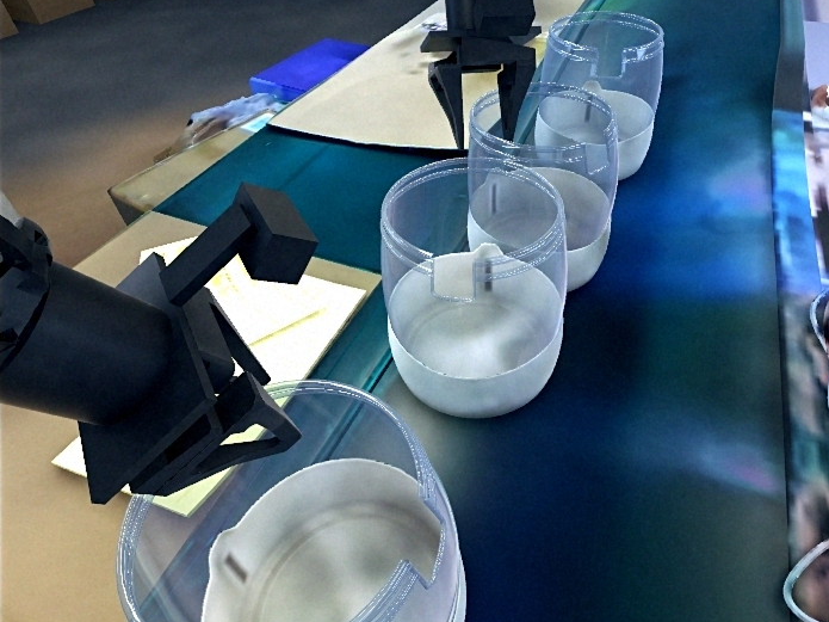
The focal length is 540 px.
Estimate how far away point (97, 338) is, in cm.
21.0
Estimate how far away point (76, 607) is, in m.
0.392
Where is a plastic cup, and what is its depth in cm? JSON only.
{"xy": [446, 253], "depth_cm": 55.8}
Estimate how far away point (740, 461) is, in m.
0.467
